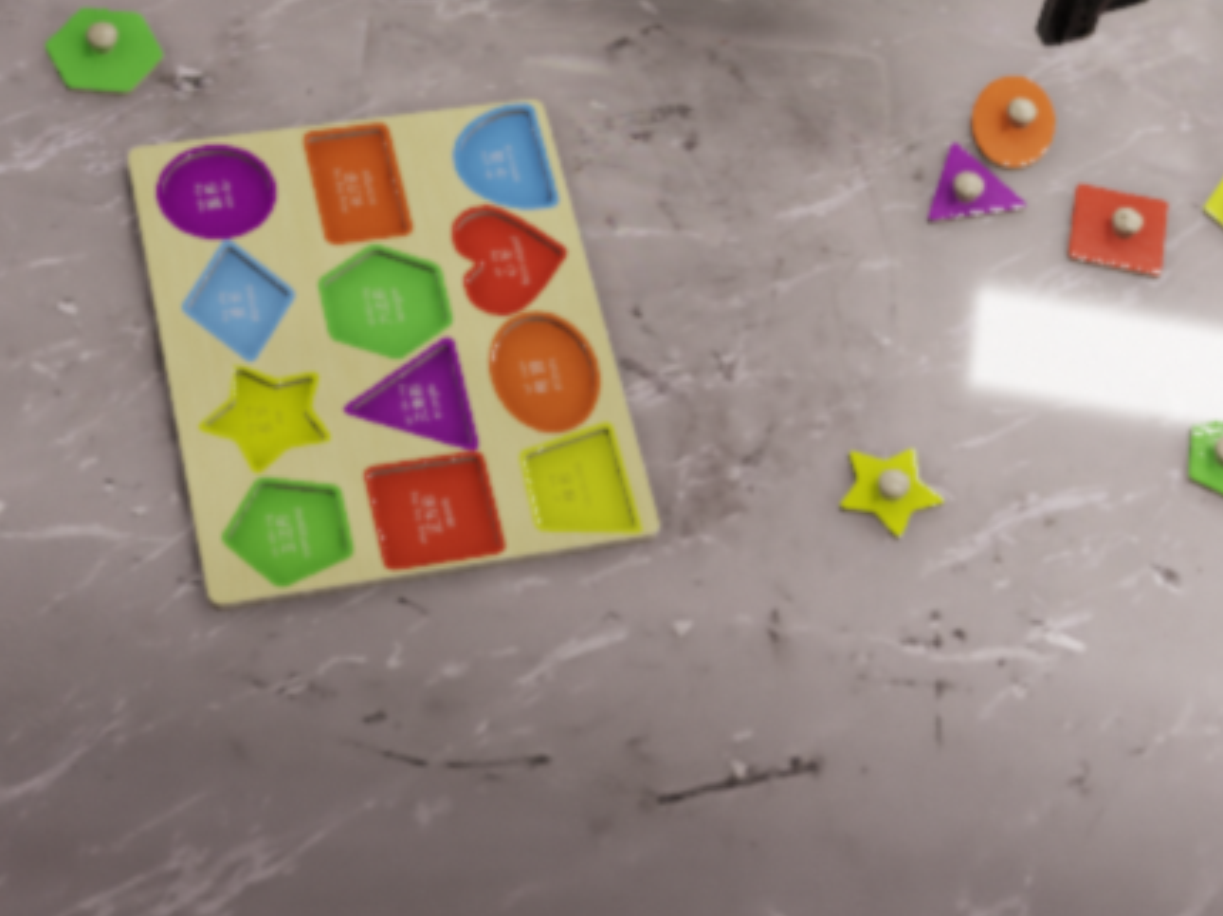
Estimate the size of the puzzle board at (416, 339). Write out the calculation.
Actual span ≈ 18.0 cm
Opposite edges: (168, 385), (599, 307)
Apparent span = √((599 - 168)² + (385 - 307)²) = 438 px
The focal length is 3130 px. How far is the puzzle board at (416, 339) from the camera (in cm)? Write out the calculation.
Distance = focal length × actual span / apparent span = 3130 × 18.0 / 438 = 128.6 cm
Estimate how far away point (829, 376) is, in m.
1.312
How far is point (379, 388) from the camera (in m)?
1.269
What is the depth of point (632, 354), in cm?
130.4
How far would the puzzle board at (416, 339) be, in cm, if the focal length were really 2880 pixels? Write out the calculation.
Distance = focal length × actual span / apparent span = 2880 × 18.0 / 438 = 118.4 cm
